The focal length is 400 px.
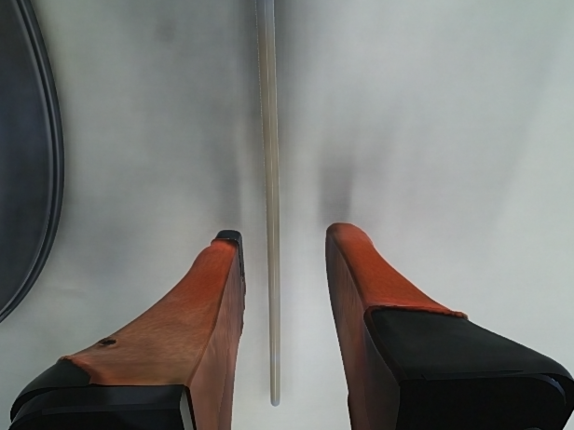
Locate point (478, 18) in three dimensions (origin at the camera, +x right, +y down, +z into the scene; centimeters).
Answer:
(5.2, -5.4, 10.9)

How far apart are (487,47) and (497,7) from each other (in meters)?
0.010

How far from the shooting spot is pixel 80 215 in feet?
0.448

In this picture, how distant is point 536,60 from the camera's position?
0.377 ft

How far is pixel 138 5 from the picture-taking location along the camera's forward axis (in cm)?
10.5

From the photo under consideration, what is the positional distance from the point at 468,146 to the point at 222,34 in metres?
0.082

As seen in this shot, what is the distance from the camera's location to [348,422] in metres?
0.205

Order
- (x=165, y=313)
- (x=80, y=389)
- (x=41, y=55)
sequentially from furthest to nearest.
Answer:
1. (x=41, y=55)
2. (x=165, y=313)
3. (x=80, y=389)

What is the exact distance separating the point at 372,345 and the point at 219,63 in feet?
0.278

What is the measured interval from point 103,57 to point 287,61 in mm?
50

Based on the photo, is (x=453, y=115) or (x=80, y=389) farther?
(x=453, y=115)

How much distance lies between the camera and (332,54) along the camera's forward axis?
4.42 inches

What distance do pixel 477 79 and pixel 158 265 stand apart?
12.2 centimetres

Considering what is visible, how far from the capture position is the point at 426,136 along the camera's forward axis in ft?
0.413

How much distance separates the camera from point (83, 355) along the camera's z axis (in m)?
0.062

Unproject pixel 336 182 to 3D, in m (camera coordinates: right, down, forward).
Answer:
(0.017, -0.011, 0.133)

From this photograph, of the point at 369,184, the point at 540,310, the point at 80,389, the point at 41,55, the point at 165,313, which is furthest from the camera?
the point at 540,310

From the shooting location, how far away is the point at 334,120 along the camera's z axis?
4.82 inches

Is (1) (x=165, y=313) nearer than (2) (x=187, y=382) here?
No

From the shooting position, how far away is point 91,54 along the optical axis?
110mm

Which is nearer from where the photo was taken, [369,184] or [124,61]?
[124,61]

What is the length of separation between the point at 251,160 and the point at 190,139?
20 millimetres

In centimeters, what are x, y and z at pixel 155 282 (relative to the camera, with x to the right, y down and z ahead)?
(-5.0, 2.6, 15.3)
